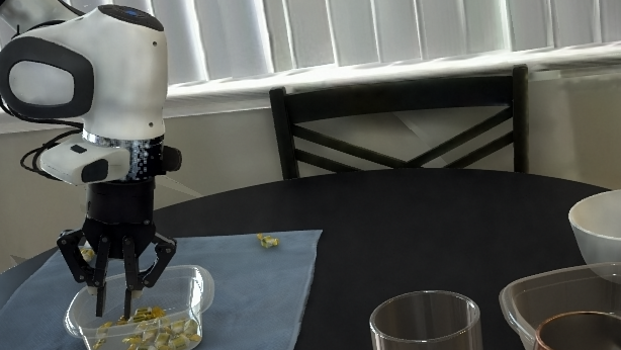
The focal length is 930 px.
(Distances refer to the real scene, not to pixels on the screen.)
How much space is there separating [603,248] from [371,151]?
2.328 ft

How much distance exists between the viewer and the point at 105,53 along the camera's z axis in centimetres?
97.4

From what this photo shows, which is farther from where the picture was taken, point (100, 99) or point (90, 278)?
point (90, 278)

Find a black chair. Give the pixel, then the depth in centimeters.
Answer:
(390, 94), 166.2 centimeters

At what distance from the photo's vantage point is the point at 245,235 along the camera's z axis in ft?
4.524

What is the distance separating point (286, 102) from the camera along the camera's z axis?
5.447ft

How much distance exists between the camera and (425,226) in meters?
1.323

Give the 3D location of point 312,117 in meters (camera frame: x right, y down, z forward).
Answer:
(0.003, -0.103, 1.676)

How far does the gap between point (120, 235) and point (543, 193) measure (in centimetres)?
64.3

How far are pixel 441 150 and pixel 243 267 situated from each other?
54.0cm

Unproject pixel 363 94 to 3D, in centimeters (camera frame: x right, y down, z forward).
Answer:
(9.5, -14.4, 166.7)

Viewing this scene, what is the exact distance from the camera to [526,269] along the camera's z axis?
114.3 cm

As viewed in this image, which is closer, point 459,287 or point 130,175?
point 130,175

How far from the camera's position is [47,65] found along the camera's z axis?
0.970 meters

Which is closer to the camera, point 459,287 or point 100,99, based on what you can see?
point 100,99

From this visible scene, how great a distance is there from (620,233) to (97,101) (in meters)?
0.643

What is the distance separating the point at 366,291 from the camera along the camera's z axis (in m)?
1.148

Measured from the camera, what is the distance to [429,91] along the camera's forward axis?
1644mm
